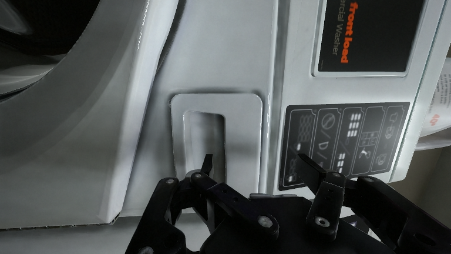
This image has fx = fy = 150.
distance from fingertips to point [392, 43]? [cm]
21.3
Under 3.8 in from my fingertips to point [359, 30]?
no
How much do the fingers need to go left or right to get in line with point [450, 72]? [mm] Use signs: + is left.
-356
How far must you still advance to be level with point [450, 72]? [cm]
11.9
